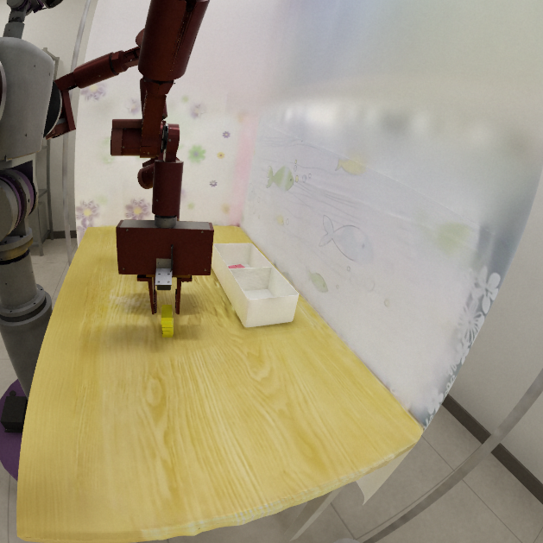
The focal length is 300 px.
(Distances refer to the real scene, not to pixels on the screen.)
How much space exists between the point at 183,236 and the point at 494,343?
56.16 inches

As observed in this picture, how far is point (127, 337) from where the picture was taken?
0.513 metres

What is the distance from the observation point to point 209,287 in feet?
2.416

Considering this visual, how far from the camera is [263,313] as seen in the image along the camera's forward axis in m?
0.609

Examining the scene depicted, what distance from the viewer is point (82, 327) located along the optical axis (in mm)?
504

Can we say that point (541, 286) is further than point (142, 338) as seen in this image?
Yes

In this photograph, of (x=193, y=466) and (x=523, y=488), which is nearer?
(x=193, y=466)

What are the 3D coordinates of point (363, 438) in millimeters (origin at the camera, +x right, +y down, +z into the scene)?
(137, 254, 389)

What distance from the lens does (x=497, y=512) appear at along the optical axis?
720mm

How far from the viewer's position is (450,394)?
133.5cm

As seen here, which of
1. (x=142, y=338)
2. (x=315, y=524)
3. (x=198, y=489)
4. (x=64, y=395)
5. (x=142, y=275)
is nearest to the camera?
(x=198, y=489)

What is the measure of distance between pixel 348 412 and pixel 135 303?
48.8 centimetres

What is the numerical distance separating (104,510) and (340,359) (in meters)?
0.480

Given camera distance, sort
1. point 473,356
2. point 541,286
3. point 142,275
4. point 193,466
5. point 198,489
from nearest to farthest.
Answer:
1. point 198,489
2. point 193,466
3. point 142,275
4. point 541,286
5. point 473,356

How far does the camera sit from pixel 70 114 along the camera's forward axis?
25.91 inches

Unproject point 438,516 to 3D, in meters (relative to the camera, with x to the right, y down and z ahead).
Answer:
(0.656, 0.992, 0.770)

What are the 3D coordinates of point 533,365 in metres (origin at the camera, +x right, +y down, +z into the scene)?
(1.158, 0.428, 0.914)

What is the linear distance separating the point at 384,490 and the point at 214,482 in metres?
1.017

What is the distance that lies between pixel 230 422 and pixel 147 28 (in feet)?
1.648

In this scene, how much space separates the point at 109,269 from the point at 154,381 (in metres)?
0.422

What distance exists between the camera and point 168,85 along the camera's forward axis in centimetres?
28.7

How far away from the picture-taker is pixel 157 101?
12.37 inches
